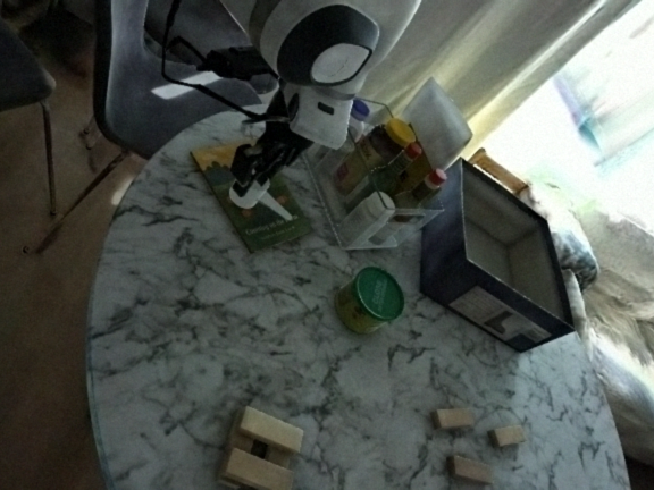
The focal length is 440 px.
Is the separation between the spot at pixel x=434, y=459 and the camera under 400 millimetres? no
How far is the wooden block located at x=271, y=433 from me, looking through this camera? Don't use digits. four hundred eighty-four millimetres
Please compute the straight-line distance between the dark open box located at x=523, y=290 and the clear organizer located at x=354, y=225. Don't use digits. four hundred sixty-eight millimetres
